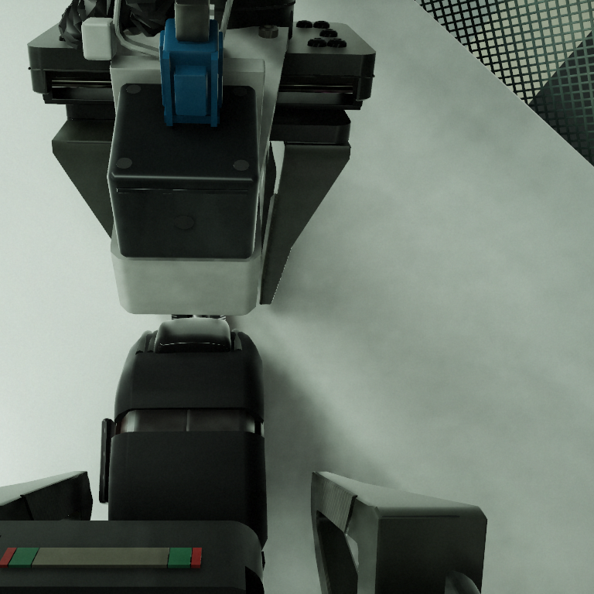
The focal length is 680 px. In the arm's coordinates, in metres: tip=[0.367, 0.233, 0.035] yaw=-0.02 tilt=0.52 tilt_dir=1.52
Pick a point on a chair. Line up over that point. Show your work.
Chair: pixel (580, 85)
Where the gripper would land: (203, 495)
Gap right in the image ≈ 0.181 m
Gap up in the image ≈ 0.195 m
Image right, in the arm's axes = (cos(yaw), sin(yaw)) = (cos(-0.02), sin(-0.02)) = (1.000, -0.020)
Image up, in the arm's axes = (-sin(yaw), cos(yaw)) = (0.020, 1.000)
Move = gap right · image right + gap up · image up = 0.181 · (1.000, -0.020) + 0.195 · (0.020, 1.000) = (0.185, 0.191) m
Target = tip + move = (0.367, 0.233) + (0.185, 0.191) = (0.552, 0.424) m
Length of the move = √(0.185² + 0.191²) = 0.266 m
Lined up already (within 0.02 m)? 0.266 ≥ 0.02, so no
